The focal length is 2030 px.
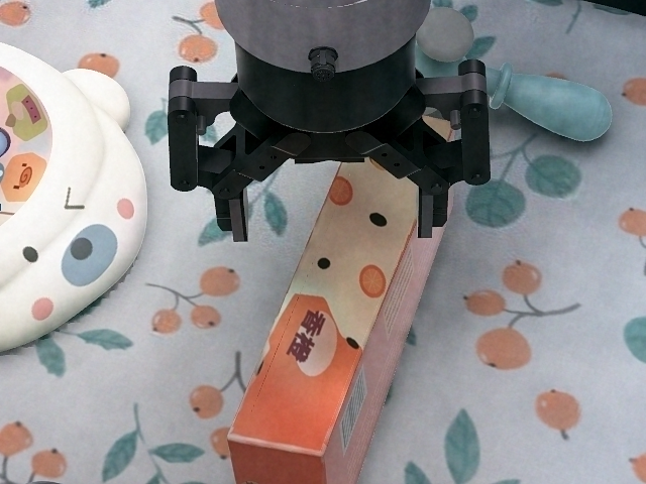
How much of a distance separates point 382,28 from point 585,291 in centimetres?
38.4

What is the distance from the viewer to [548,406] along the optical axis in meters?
1.086

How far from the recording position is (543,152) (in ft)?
3.876

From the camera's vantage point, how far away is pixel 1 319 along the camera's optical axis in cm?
109.4

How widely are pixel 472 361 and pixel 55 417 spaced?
0.227 metres

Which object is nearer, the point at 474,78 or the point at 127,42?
the point at 474,78

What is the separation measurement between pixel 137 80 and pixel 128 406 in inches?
8.89

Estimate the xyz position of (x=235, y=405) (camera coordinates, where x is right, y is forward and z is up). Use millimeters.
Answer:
(-47, 1091, -88)

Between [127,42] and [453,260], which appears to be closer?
[453,260]

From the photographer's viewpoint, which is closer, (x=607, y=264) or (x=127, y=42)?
(x=607, y=264)

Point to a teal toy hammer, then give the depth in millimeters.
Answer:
(588, 121), 1162 millimeters

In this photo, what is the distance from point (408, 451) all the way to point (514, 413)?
6.1 cm

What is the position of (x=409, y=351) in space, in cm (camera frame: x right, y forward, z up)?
(4.7, 110.7, -6.0)

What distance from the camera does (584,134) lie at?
1.167 metres

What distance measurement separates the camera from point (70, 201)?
1119 mm

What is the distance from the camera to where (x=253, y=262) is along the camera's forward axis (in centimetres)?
114.3

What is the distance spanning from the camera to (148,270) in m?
1.141

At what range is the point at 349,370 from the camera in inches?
39.52
